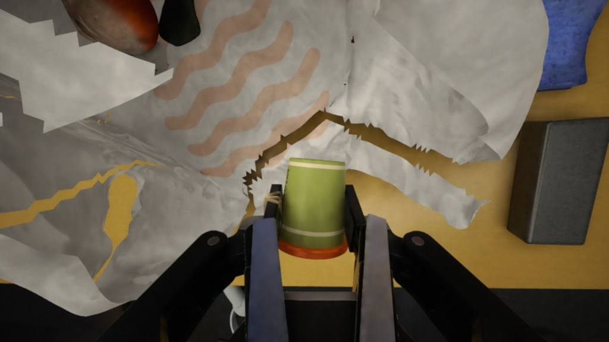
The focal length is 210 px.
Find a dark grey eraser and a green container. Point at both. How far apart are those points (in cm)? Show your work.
Dark grey eraser: pixel (543, 212), depth ≈ 20.9 cm
Green container: pixel (320, 210), depth ≈ 11.9 cm
Offset across the image ≈ 22.6 cm
Depth offset = 20.9 − 11.9 = 9.0 cm
Straight-line distance = √(offset across the image² + depth offset²) = √(22.6² + 9.0²) = 24.3 cm
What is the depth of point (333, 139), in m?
0.229
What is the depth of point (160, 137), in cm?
30.7
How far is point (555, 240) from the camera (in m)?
0.213
